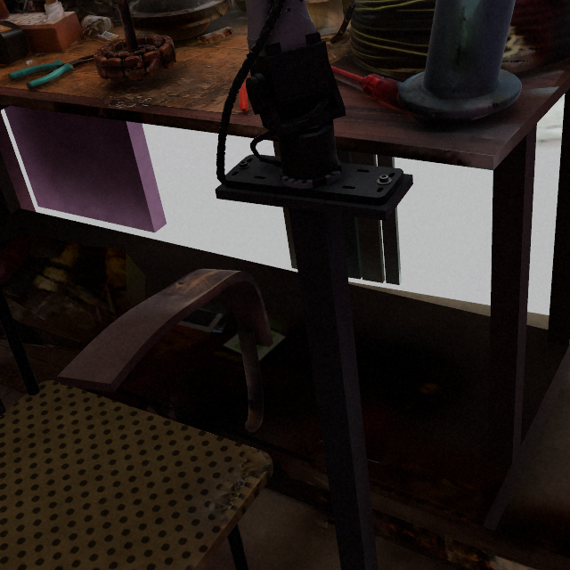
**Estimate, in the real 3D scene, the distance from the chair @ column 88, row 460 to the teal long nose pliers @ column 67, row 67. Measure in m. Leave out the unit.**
0.664

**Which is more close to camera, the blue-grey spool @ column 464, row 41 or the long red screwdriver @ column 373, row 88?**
blue-grey spool

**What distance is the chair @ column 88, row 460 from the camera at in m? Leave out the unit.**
1.185

